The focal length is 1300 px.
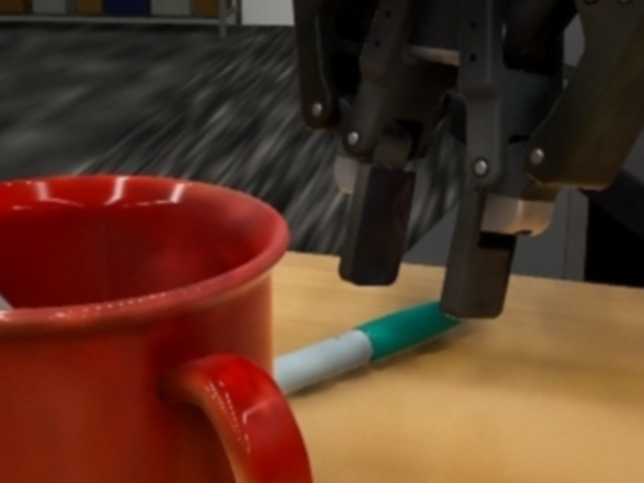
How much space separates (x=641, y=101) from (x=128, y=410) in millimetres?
185

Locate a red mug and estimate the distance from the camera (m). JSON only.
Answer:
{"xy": [159, 449], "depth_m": 0.227}

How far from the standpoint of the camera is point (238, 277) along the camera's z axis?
0.23 m

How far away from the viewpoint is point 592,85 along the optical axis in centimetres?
33.9

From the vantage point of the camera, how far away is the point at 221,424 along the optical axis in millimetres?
211

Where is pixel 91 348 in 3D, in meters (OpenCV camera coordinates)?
(-0.039, 0.018, 0.216)

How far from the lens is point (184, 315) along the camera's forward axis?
0.22m

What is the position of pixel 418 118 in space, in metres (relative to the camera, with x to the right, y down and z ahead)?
(0.030, -0.038, 0.405)

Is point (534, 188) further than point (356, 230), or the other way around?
point (356, 230)

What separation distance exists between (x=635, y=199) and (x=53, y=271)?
52.0 centimetres

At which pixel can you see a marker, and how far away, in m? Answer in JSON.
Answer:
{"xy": [308, 366], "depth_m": 0.372}

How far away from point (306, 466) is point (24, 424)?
0.05 metres

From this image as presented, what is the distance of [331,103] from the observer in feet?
1.34

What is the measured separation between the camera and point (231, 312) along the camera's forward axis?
0.23 meters

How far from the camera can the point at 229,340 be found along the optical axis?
23.3 cm

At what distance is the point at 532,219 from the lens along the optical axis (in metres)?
0.37

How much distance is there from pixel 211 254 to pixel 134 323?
0.215 ft
